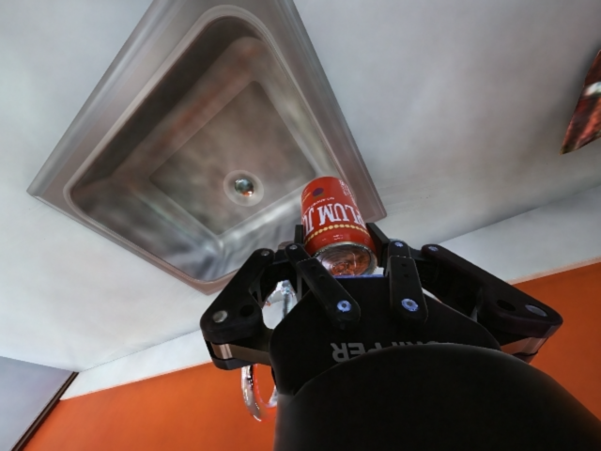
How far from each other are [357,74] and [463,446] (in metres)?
0.273

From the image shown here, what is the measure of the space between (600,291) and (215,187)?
627mm

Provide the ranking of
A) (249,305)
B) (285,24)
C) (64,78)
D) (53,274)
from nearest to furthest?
(249,305) → (285,24) → (64,78) → (53,274)

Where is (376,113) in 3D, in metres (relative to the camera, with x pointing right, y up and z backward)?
(0.094, 0.140, -0.230)

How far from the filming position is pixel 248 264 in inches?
4.11

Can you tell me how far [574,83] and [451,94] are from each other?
0.443 ft

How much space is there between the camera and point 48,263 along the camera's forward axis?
413mm

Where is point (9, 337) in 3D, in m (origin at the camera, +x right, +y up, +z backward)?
(-1.059, -0.409, -0.674)

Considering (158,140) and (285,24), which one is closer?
(285,24)

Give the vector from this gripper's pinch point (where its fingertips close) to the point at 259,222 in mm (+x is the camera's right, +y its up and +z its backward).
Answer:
(-135, 14, -303)

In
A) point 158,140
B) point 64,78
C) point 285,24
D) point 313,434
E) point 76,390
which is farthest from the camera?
point 76,390

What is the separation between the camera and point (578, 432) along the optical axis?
27 millimetres

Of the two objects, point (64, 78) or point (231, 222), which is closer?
point (64, 78)

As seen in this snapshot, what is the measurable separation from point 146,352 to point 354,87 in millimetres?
1046

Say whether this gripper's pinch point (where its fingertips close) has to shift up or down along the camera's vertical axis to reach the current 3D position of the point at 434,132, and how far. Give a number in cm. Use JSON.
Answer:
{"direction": "up", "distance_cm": 12.8}

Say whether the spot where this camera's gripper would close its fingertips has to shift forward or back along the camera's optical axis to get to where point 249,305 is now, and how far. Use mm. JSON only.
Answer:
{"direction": "back", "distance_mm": 92}

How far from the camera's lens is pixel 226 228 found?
49.6cm

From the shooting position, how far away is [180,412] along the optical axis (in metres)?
0.461

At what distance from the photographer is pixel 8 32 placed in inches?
7.39

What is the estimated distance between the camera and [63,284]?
462 mm

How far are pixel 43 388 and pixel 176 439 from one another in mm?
1045

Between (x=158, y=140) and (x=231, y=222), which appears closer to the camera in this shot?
(x=158, y=140)

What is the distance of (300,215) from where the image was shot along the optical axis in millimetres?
423

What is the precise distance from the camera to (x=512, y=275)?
0.277 m

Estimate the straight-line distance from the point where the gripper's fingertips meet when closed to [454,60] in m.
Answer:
0.230

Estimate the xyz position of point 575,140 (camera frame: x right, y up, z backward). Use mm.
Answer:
(302, 93, -203)

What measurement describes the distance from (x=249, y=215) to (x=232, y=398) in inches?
16.33
